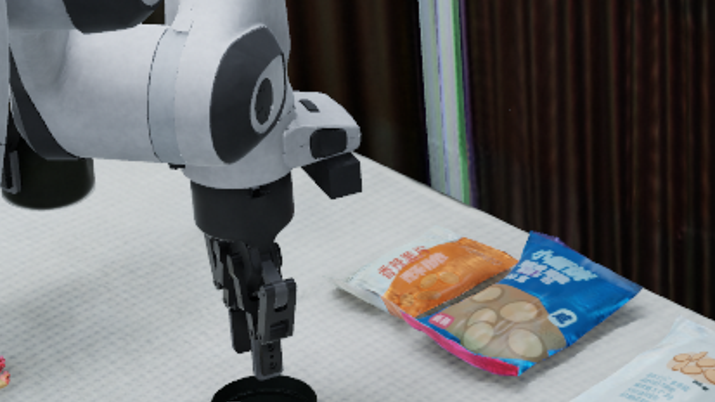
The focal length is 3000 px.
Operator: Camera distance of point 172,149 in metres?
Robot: 2.06 metres.
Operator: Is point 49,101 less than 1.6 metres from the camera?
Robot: No.
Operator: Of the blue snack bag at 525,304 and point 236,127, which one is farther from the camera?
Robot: The blue snack bag at 525,304.
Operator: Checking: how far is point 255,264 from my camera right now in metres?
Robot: 2.20 metres.
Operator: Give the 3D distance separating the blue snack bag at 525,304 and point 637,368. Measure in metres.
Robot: 0.11 metres.
